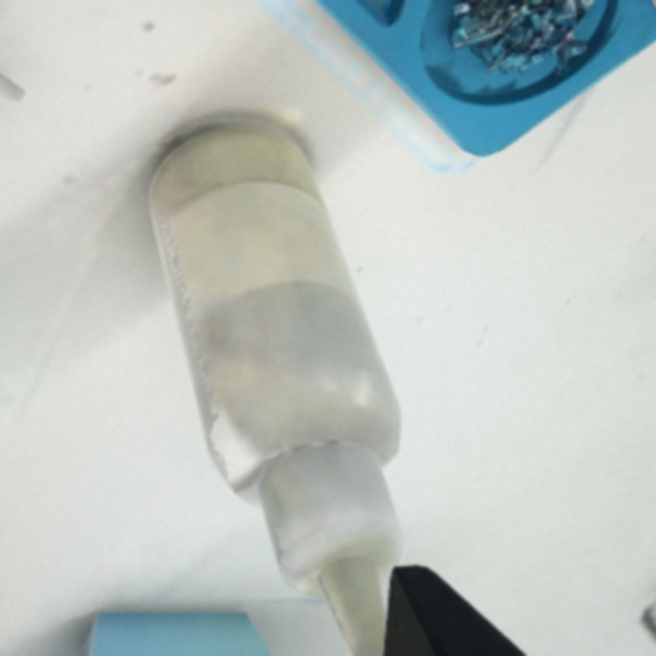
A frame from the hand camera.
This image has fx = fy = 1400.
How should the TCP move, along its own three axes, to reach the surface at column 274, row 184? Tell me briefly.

Shift 0.021 meters right, 0.028 meters down and 0.152 meters forward.

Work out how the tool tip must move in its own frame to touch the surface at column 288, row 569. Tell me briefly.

Shift 0.020 meters right, 0.065 meters down and 0.086 meters forward.

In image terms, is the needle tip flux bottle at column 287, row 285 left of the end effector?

nope

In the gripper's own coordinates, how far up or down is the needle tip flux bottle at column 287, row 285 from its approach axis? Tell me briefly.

Go 0.035 meters down.

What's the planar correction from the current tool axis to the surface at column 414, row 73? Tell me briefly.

Go 0.048 meters right and 0.011 meters down.

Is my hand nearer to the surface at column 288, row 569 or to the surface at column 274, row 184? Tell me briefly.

My pick is the surface at column 288, row 569.

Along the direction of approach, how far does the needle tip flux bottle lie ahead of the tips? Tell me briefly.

Looks like 0.127 meters.

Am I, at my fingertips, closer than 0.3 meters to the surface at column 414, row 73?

yep

